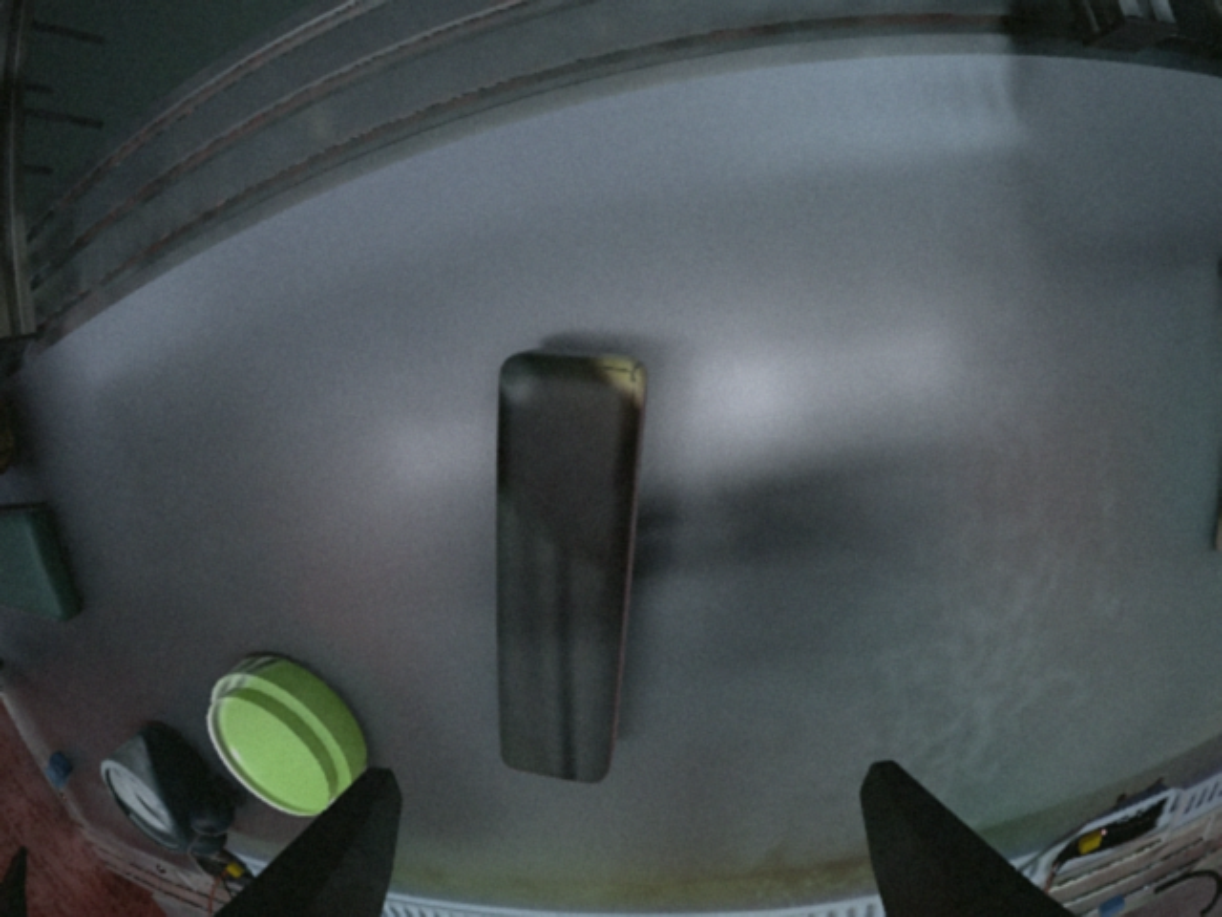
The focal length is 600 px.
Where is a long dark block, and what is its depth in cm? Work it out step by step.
Position in the image: (545, 671)
Endpoints: (494, 561), (631, 571)
Size in the image = √((631 - 494)² + (571 - 561)²) = 137 px
Physical size ≈ 4.2 cm
Depth = focal length × physical size / size in the image = 600 × 4.2 / 137 = 18.4 cm
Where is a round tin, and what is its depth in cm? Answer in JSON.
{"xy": [300, 744], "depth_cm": 21.6}
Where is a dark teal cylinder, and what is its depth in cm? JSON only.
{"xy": [199, 809], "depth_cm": 25.3}
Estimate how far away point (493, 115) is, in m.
0.18
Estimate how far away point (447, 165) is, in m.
0.18
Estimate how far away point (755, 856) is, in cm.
23.6
